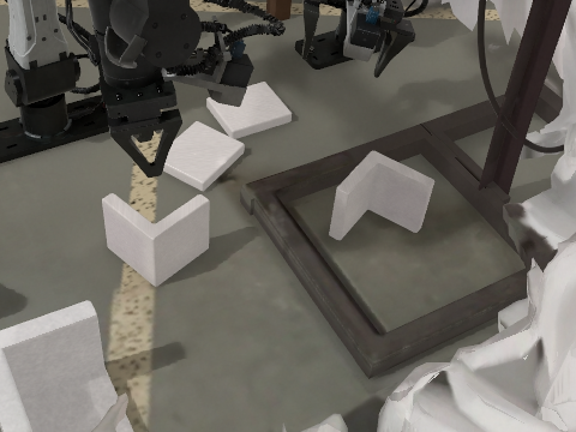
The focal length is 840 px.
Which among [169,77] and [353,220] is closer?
[169,77]

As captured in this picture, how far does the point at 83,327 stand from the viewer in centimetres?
82.2

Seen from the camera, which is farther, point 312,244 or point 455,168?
point 455,168

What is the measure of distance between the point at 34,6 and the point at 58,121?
0.198m

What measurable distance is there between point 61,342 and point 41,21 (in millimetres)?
401

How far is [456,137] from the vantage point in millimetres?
1222

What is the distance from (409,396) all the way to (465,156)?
1.453 feet

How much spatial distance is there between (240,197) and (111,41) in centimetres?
40.2

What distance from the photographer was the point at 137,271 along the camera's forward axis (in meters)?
1.010

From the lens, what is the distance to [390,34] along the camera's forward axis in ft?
3.571

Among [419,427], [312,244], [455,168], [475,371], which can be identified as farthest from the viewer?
[455,168]

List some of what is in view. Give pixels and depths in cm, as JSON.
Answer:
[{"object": "brown stand", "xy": [493, 297], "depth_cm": 99.0}, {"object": "black cord", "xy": [485, 75], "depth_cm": 97.0}]

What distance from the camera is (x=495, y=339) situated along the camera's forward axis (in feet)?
2.809

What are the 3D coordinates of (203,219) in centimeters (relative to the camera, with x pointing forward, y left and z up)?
(99.6, 10.1, -0.4)

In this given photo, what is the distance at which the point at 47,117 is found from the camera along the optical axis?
1.113 metres

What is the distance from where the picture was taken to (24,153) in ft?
3.703

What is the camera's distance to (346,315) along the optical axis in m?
0.955

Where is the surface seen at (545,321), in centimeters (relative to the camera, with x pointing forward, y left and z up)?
(82.7, -25.3, -10.3)
